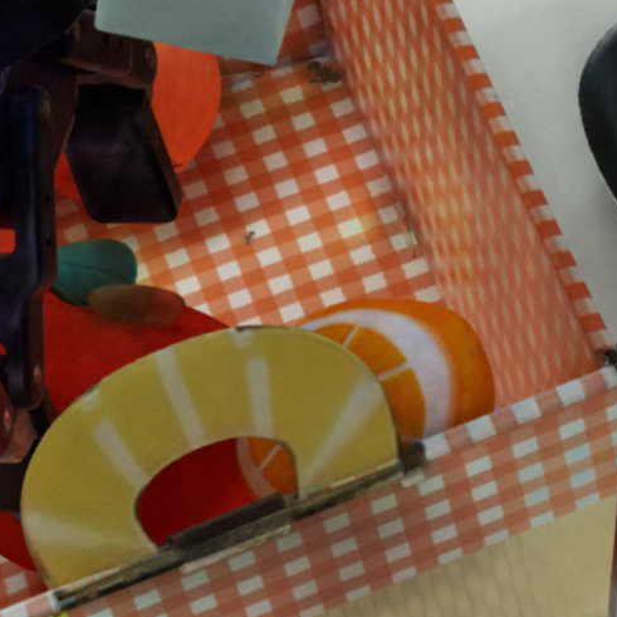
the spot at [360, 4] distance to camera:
1218 millimeters
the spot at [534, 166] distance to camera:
1238 millimeters
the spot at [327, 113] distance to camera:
1257 millimeters
